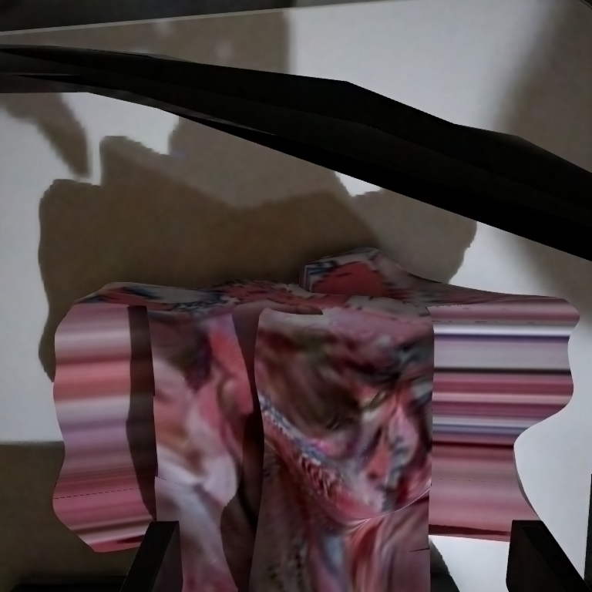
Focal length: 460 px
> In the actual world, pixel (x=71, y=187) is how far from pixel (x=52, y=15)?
606 mm
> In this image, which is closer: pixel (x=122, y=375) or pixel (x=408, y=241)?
pixel (x=122, y=375)
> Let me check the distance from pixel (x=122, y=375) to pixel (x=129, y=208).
89 mm
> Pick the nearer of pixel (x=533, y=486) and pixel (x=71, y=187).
pixel (x=71, y=187)
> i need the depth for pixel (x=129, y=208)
234 mm
